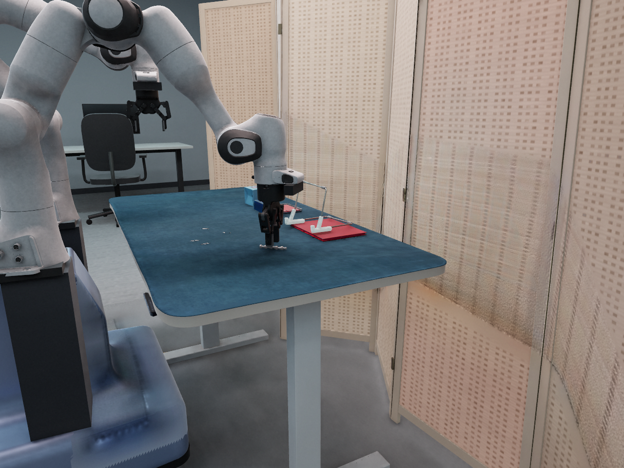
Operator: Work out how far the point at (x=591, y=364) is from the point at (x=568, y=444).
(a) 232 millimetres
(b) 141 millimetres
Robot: (a) 232 millimetres
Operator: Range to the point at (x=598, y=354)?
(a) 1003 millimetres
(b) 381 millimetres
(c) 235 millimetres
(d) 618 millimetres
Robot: (a) 1003 millimetres
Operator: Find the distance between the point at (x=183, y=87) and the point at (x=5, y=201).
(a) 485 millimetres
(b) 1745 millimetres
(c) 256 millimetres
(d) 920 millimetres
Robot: (a) 485 millimetres
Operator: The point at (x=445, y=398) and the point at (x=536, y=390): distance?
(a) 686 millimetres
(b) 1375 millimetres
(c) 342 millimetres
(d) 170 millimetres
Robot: (c) 342 millimetres
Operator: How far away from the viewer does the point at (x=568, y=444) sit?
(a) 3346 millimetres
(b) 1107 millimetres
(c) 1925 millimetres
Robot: (b) 1107 millimetres
